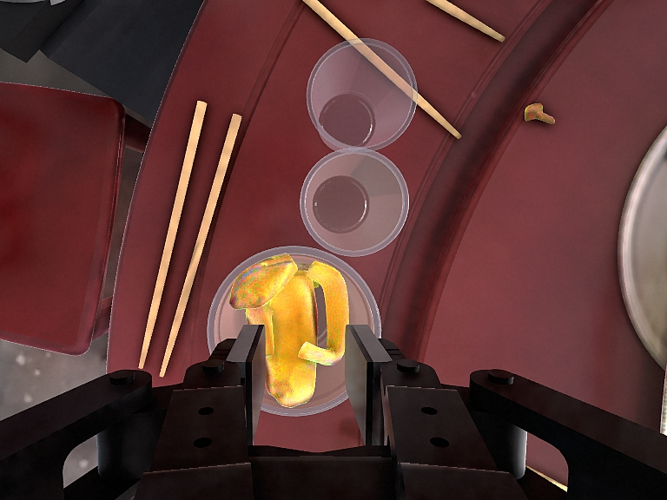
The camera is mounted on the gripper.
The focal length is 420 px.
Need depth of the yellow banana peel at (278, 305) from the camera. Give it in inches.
around 12.8 in
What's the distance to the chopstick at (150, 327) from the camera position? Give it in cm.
around 33.8 cm
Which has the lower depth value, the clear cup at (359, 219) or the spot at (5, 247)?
the clear cup at (359, 219)
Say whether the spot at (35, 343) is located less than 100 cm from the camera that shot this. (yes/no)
yes
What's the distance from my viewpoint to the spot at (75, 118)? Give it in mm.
around 636 mm
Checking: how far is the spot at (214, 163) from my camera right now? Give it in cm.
around 33.6 cm
